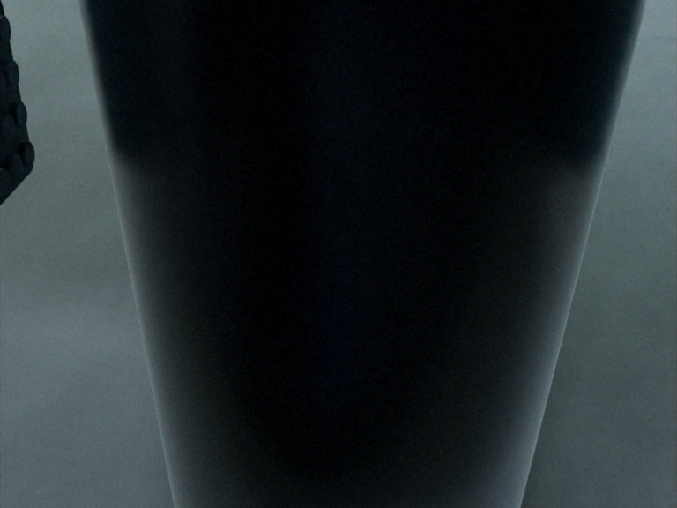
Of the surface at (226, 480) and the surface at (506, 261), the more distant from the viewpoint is the surface at (226, 480).
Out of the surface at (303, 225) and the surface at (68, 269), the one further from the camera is the surface at (68, 269).
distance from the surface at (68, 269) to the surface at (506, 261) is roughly 14.6 cm
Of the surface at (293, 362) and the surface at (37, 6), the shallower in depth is the surface at (293, 362).
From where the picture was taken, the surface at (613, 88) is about 7.3 cm away.
